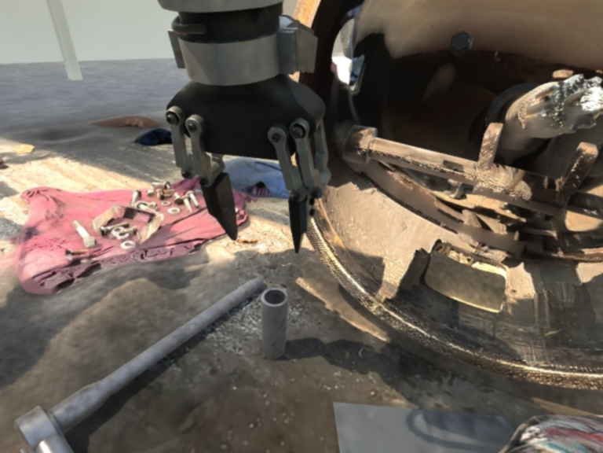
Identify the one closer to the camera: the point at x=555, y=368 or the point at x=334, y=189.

Should be the point at x=555, y=368.

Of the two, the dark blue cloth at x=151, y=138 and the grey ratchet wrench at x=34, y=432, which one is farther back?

I think the dark blue cloth.

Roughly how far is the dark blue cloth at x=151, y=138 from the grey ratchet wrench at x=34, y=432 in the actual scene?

It's about 832 millimetres.

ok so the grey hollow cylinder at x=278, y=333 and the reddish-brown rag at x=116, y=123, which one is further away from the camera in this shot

The reddish-brown rag is more distant.

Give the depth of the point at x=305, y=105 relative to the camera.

Approximately 179 millimetres.

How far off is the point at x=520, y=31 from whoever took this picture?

Close to 404 millimetres.

